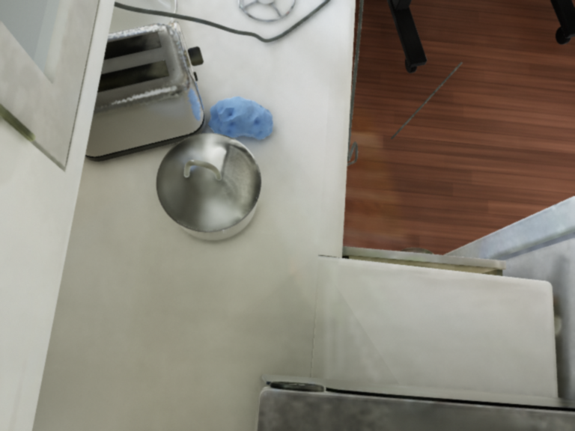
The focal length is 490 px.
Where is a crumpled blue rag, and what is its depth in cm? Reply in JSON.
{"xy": [246, 120], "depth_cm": 91.6}
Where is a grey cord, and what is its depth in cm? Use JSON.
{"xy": [234, 31], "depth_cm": 95.0}
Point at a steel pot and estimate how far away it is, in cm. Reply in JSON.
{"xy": [205, 236], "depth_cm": 87.5}
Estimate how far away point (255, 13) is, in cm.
104.5
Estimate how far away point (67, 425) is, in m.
0.83
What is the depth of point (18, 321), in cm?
36.4
